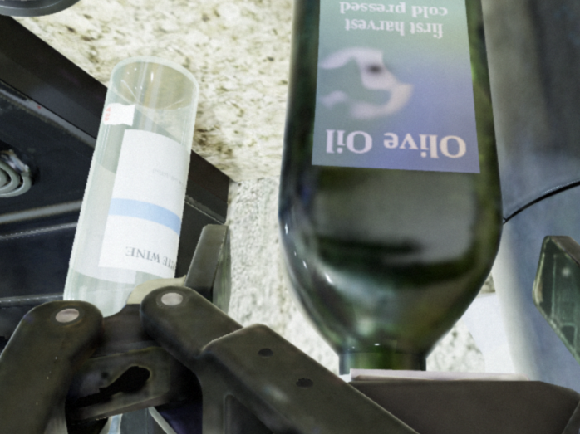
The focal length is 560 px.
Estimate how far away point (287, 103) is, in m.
0.199
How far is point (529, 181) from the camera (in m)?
0.265
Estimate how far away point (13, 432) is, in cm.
7.6
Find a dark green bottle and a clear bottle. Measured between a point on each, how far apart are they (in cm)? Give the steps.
Dark green bottle: at (402, 46), depth: about 20.0 cm
Clear bottle: at (132, 127), depth: about 41.8 cm
Difference across the image: about 15.9 cm
Depth difference = 41.8 - 20.0 = 21.8 cm
Straight-line distance = sqrt(difference across the image^2 + depth difference^2) = sqrt(15.9^2 + 21.8^2) = 27.0 cm
